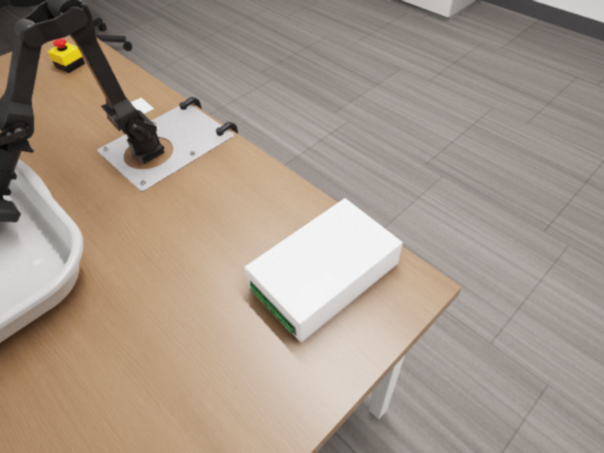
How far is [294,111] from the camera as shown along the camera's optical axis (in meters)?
2.495

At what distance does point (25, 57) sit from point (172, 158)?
0.386 meters

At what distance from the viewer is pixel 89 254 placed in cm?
97.6

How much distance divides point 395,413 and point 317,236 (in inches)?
33.66

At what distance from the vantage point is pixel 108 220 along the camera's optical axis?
1037mm

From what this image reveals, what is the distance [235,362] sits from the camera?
2.652ft

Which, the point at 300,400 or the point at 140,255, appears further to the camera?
the point at 140,255

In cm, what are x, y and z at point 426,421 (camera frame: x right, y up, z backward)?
(39.3, -61.6, -143.7)

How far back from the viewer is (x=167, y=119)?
1264mm

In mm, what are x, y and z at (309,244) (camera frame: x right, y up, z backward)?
(14, -35, -875)

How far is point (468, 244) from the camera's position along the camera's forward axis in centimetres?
187.3

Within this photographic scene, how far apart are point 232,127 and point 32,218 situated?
52.8 centimetres

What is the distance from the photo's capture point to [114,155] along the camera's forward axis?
46.24 inches

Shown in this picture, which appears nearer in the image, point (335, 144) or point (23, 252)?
point (23, 252)

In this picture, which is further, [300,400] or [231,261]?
[231,261]

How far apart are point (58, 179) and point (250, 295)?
61.0cm

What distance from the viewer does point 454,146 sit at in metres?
2.265
